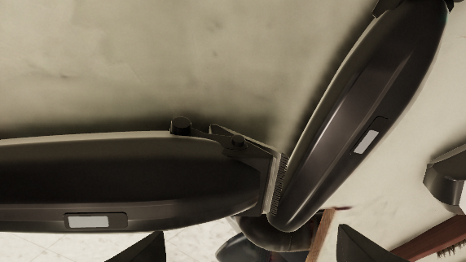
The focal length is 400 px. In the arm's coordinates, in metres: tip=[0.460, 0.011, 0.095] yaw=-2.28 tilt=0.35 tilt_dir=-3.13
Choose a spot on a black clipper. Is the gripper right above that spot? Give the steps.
Black clipper: at (33, 185)
Spot straight below the gripper: (217, 116)
Error right in the image ~ -0.082 m
Error up in the image ~ 0.002 m
Image right, in the arm's axes = (cos(yaw), sin(yaw)) = (cos(-2.28), sin(-2.28)) = (-0.651, -0.759)
Image up, in the arm's axes = (-sin(yaw), cos(yaw)) = (0.759, -0.651)
Move = error right * image right + error up * image up = -0.082 * (-0.651, -0.759) + 0.002 * (0.759, -0.651) = (0.055, 0.061) m
Goal = tip + move = (0.460, 0.011) + (0.055, 0.061) = (0.515, 0.072) m
Distance to move = sqrt(0.055**2 + 0.061**2) = 0.082 m
Lined up (within 0.02 m)? 0.082 >= 0.02, so no
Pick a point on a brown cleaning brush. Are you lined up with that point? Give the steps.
Brown cleaning brush: at (438, 243)
Spot straight below the gripper: (217, 116)
Error right in the image ~ 0.164 m
Error up in the image ~ -0.137 m
Image right, in the arm's axes = (cos(yaw), sin(yaw)) = (cos(-2.28), sin(-2.28)) = (-0.651, -0.759)
Image up, in the arm's axes = (-sin(yaw), cos(yaw)) = (0.759, -0.651)
Move = error right * image right + error up * image up = 0.164 * (-0.651, -0.759) + (-0.137) * (0.759, -0.651) = (-0.211, -0.035) m
Goal = tip + move = (0.460, 0.011) + (-0.211, -0.035) = (0.249, -0.024) m
Distance to move = sqrt((-0.211)**2 + (-0.035)**2) = 0.214 m
Lined up (within 0.02 m)? 0.214 >= 0.02, so no
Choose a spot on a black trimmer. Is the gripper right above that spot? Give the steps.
Black trimmer: at (407, 24)
Spot straight below the gripper: (217, 116)
Error right in the image ~ 0.084 m
Error up in the image ~ 0.052 m
Image right, in the arm's axes = (cos(yaw), sin(yaw)) = (cos(-2.28), sin(-2.28)) = (-0.651, -0.759)
Image up, in the arm's axes = (-sin(yaw), cos(yaw)) = (0.759, -0.651)
Move = error right * image right + error up * image up = 0.084 * (-0.651, -0.759) + 0.052 * (0.759, -0.651) = (-0.015, -0.098) m
Goal = tip + move = (0.460, 0.011) + (-0.015, -0.098) = (0.445, -0.087) m
Distance to move = sqrt((-0.015)**2 + (-0.098)**2) = 0.099 m
Lined up (within 0.02 m)? 0.099 >= 0.02, so no
